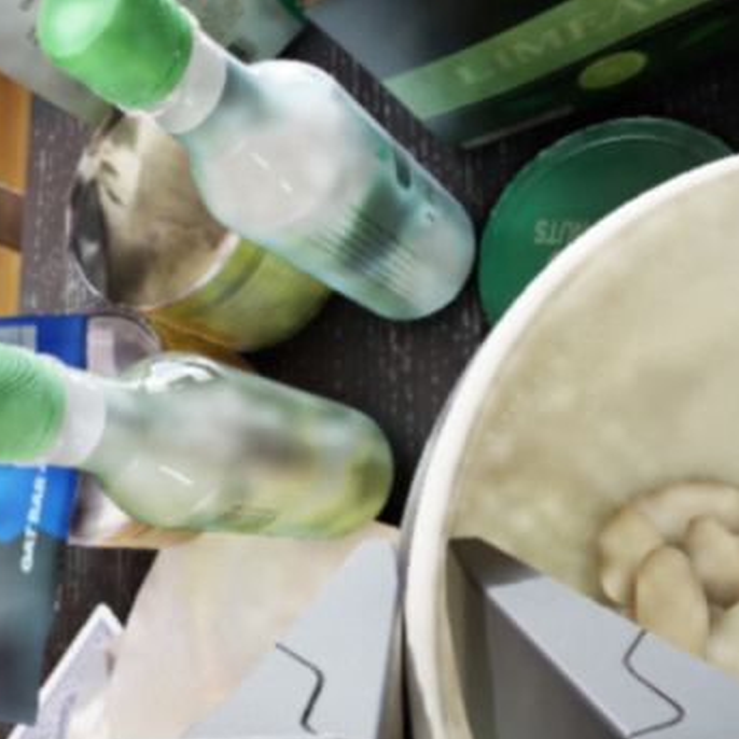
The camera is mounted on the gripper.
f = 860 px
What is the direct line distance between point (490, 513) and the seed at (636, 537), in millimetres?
32
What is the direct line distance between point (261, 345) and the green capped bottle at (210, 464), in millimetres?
128
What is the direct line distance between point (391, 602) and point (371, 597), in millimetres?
2
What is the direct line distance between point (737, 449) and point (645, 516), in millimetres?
19
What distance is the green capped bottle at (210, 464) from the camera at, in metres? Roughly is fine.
0.21
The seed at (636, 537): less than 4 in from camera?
no
